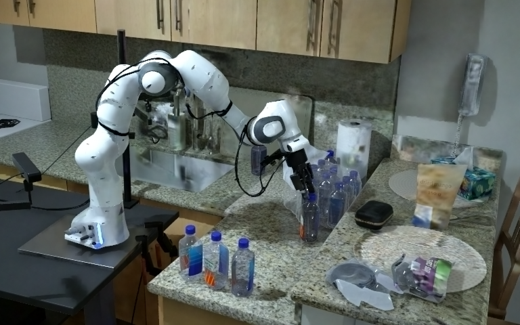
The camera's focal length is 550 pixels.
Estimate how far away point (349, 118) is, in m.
2.495
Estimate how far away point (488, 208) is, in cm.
200.1
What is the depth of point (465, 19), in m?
2.186
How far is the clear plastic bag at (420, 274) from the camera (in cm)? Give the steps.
True size ≈ 15.3 cm
Edges: (391, 265), (446, 282)
Apparent size = √((446 - 391)² + (282 - 265)²) = 58 px
Distance = focal length · true size / apparent size = 550 · 15.3 / 58 = 145.1 cm
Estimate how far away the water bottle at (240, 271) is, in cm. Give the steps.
True size ≈ 6.7 cm
Edges: (231, 271), (253, 271)
Apparent size = 253 - 231 = 22 px
Distance = focal length · true size / apparent size = 550 · 6.7 / 22 = 167.5 cm
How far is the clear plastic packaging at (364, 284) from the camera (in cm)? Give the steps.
True size ≈ 19.7 cm
Edges: (335, 265), (392, 304)
Apparent size = √((392 - 335)² + (304 - 265)²) = 69 px
Distance = focal length · true size / apparent size = 550 · 19.7 / 69 = 157.0 cm
